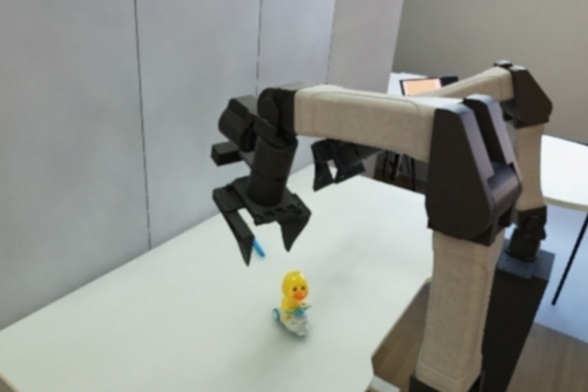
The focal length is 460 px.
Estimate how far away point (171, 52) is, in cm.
99.1
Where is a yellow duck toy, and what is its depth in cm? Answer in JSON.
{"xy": [295, 283], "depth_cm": 85.1}
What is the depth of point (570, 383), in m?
1.787
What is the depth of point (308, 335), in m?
0.885
